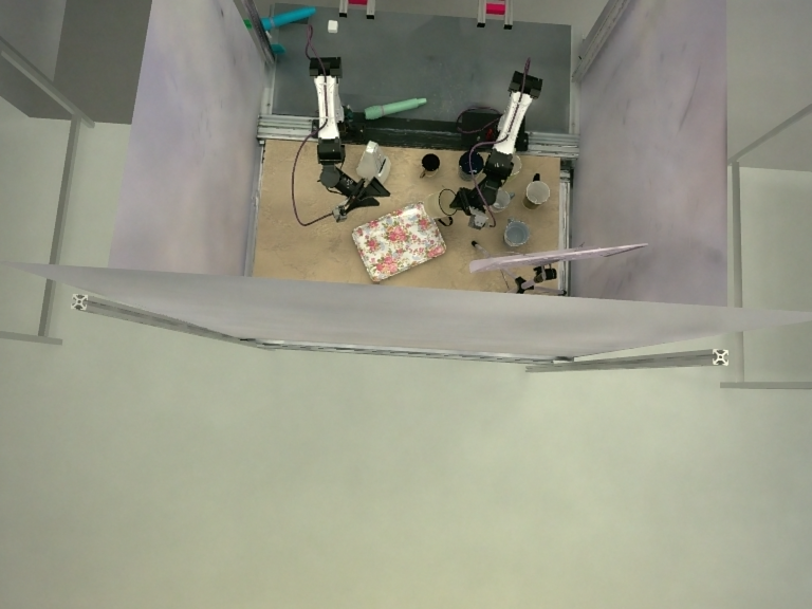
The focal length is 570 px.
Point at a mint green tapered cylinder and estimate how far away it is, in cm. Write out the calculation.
Location: (398, 108)
Endpoints: (364, 114), (426, 99)
Apparent span = sqrt((426 - 364)^2 + (114 - 99)^2) = 64 px
Physical span ≈ 23.7 cm
Depth = focal length * physical span / apparent span = 570 * 23.7 / 64 = 211.1 cm
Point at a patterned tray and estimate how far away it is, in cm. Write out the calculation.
Location: (397, 234)
Endpoints: (361, 257), (436, 225)
Apparent span = sqrt((436 - 361)^2 + (257 - 225)^2) = 82 px
Physical span ≈ 29.8 cm
Depth = focal length * physical span / apparent span = 570 * 29.8 / 82 = 207.1 cm
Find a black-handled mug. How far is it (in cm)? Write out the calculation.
Location: (537, 191)
Endpoints: (527, 209), (543, 183)
Apparent span = sqrt((543 - 527)^2 + (209 - 183)^2) = 31 px
Physical span ≈ 10.5 cm
Depth = focal length * physical span / apparent span = 570 * 10.5 / 31 = 193.1 cm
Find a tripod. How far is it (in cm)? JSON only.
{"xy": [475, 268], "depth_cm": 161.4}
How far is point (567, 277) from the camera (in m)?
2.087
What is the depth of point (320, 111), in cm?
171.3
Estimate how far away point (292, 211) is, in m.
2.083
